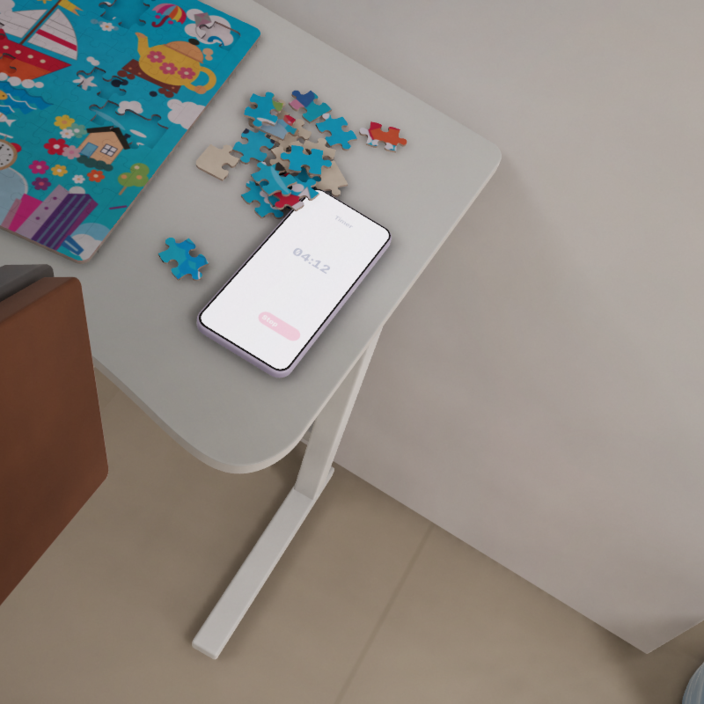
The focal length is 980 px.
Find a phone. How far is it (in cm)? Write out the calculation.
Pixel: (262, 314)
Edges: (255, 250), (336, 314)
Apparent span = sqrt((336 - 255)^2 + (314 - 250)^2) = 103 px
True span: about 8.2 cm
Distance from the camera = focal length * true span / apparent span = 980 * 8.2 / 103 = 78.0 cm
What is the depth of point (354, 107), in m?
0.88
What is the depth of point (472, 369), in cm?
118.6
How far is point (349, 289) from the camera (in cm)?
76.9
